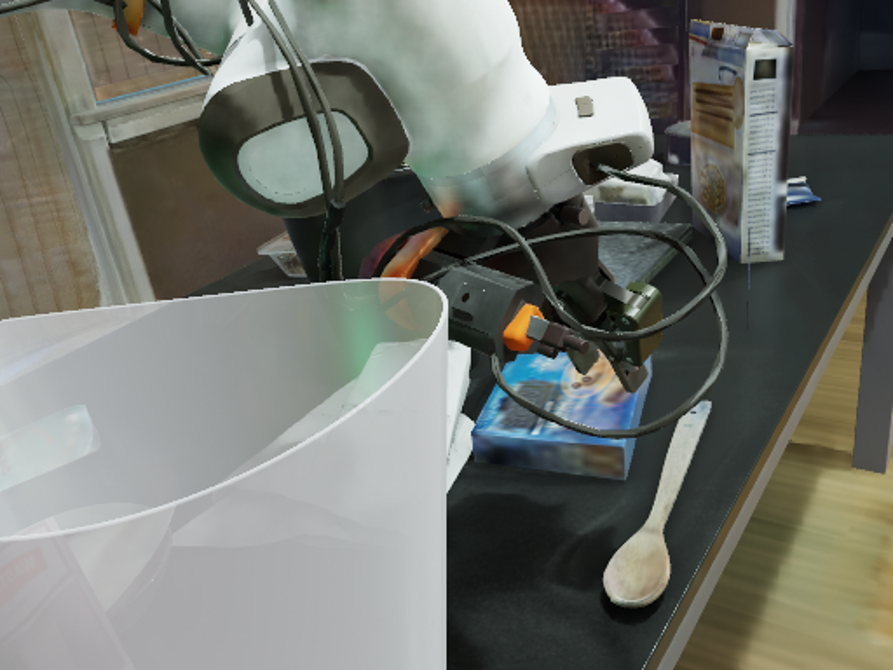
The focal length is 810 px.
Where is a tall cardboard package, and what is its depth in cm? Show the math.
Position in the image: (722, 109)
Endpoints: (730, 256), (742, 26)
Span in pixels = √((742 − 730)² + (256 − 26)²) = 230 px
True span ≈ 31.2 cm
Depth = focal length × true span / span in pixels = 810 × 31.2 / 230 = 109.9 cm
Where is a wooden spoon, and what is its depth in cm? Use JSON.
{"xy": [635, 564], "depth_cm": 62.6}
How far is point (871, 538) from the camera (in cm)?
167.8
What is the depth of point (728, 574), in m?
1.642
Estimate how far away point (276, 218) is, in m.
2.238
